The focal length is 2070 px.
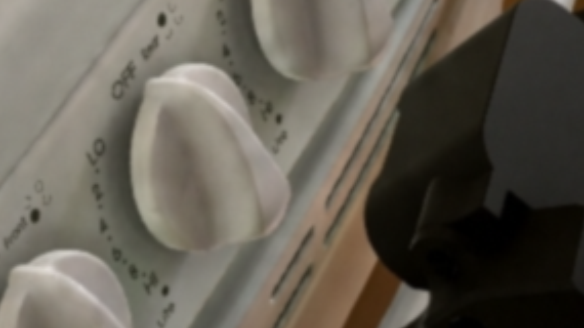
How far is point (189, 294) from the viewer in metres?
0.584

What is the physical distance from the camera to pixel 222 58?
1.928 feet

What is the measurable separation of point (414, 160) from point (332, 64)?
25.3 cm

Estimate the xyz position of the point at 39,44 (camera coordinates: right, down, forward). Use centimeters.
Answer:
(-6.4, -3.0, 52.1)

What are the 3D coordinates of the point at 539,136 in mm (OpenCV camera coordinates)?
(41, -5, 344)

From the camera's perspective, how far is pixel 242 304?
0.638 metres

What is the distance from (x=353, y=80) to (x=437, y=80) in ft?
1.093

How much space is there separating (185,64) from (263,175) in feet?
0.122

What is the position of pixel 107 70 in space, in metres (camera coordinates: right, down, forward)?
(-0.049, -0.025, 0.544)

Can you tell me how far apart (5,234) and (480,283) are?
8.48 inches

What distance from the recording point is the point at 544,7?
1.185 feet

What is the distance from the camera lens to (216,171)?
1.807 ft

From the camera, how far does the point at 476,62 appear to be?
0.355 m

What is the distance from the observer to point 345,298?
0.761 meters

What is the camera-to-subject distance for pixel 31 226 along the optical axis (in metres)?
0.523

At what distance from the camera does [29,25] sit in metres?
0.519
